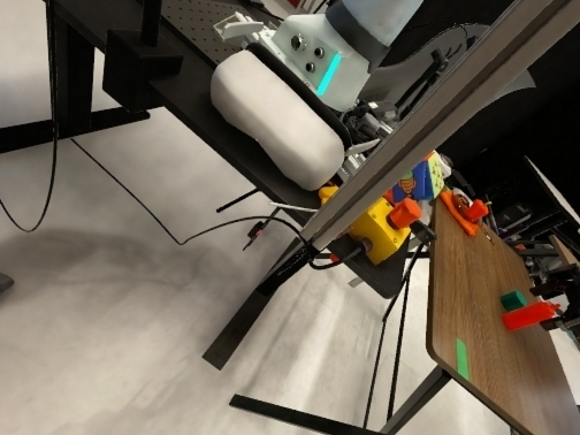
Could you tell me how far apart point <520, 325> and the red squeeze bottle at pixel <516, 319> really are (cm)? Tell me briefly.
I get 1.4 cm.
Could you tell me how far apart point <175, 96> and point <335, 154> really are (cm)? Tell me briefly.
I get 23.7 cm.
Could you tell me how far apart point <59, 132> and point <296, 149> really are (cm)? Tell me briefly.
I get 104.7 cm.
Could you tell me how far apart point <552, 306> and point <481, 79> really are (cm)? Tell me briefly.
I get 54.3 cm.
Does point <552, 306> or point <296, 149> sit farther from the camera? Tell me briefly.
Point <552, 306> is deeper.
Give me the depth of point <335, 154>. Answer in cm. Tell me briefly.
Somewhere near 37.0 cm.
